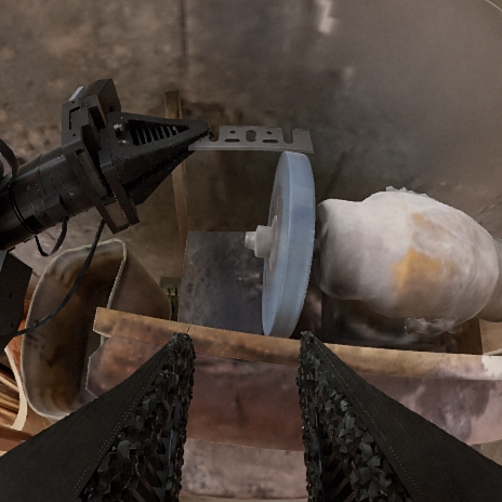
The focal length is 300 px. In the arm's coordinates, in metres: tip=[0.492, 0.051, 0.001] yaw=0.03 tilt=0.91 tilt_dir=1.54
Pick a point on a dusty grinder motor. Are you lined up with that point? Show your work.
Dusty grinder motor: at (423, 290)
Going straight down, the gripper lands at: (237, 362)
Gap right in the image ≈ 0.118 m
Gap up in the image ≈ 0.039 m
Image right, in the arm's axes = (cos(yaw), sin(yaw)) = (cos(0.03), sin(0.03)) = (1.000, 0.030)
Image up, in the arm's axes = (-sin(yaw), cos(yaw)) = (-0.030, 1.000)
Move = gap right × image right + gap up × image up = 0.118 × (1.000, 0.030) + 0.039 × (-0.030, 1.000) = (0.117, 0.043) m
New position = tip + move = (0.492, 0.051) + (0.117, 0.043) = (0.609, 0.094) m
Length of the move = √(0.117² + 0.043²) = 0.125 m
Lined up (within 0.02 m)? 0.125 ≥ 0.02, so no
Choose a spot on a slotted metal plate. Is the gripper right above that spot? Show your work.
Slotted metal plate: at (303, 140)
Going straight down, the gripper lands at: (237, 362)
Gap right in the image ≈ 0.049 m
Gap up in the image ≈ 0.162 m
Image right, in the arm's axes = (cos(yaw), sin(yaw)) = (cos(0.03), sin(0.03)) = (1.000, 0.030)
Image up, in the arm's axes = (-sin(yaw), cos(yaw)) = (-0.030, 1.000)
Move = gap right × image right + gap up × image up = 0.049 × (1.000, 0.030) + 0.162 × (-0.030, 1.000) = (0.044, 0.163) m
New position = tip + move = (0.492, 0.051) + (0.044, 0.163) = (0.536, 0.214) m
Length of the move = √(0.044² + 0.163²) = 0.169 m
Lined up (within 0.02 m)? 0.169 ≥ 0.02, so no
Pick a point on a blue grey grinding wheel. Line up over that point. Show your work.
Blue grey grinding wheel: at (280, 295)
Going straight down, the gripper lands at: (237, 362)
Gap right in the image ≈ 0.024 m
Gap up in the image ≈ 0.036 m
Image right, in the arm's axes = (cos(yaw), sin(yaw)) = (cos(0.03), sin(0.03)) = (1.000, 0.030)
Image up, in the arm's axes = (-sin(yaw), cos(yaw)) = (-0.030, 1.000)
Move = gap right × image right + gap up × image up = 0.024 × (1.000, 0.030) + 0.036 × (-0.030, 1.000) = (0.023, 0.037) m
New position = tip + move = (0.492, 0.051) + (0.023, 0.037) = (0.515, 0.088) m
Length of the move = √(0.023² + 0.037²) = 0.044 m
Already lined up (within 0.02 m)? 0.044 ≥ 0.02, so no
